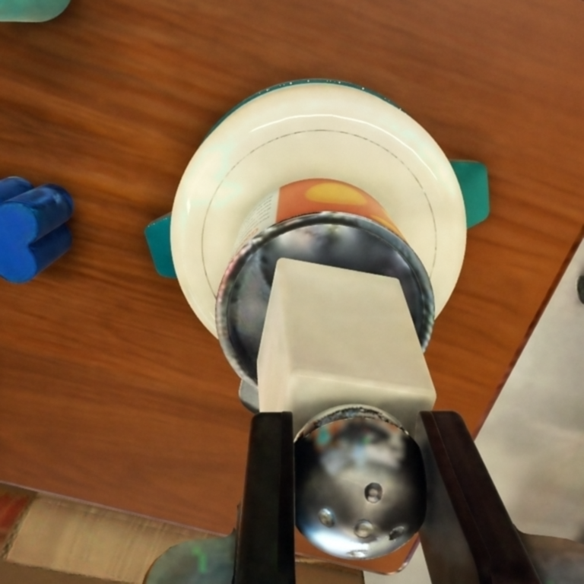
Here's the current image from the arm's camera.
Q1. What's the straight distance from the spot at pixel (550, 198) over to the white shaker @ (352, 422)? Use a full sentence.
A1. Going straight from the spot at pixel (550, 198) to the white shaker @ (352, 422) covers 21.7 cm.

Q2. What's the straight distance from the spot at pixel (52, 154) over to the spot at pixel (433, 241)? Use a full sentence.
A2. Going straight from the spot at pixel (52, 154) to the spot at pixel (433, 241) covers 17.9 cm.

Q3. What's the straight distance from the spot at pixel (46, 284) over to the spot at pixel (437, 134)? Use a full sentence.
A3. Going straight from the spot at pixel (46, 284) to the spot at pixel (437, 134) covers 20.9 cm.

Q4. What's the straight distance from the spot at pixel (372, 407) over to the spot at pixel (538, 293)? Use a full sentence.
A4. Going straight from the spot at pixel (372, 407) to the spot at pixel (538, 293) covers 21.6 cm.

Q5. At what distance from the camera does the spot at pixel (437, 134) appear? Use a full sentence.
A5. In camera coordinates, the spot at pixel (437, 134) has a depth of 25.0 cm.

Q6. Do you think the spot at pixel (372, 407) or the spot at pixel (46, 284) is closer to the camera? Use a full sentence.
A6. Between the spot at pixel (372, 407) and the spot at pixel (46, 284), the one that comes first in depth is the spot at pixel (372, 407).

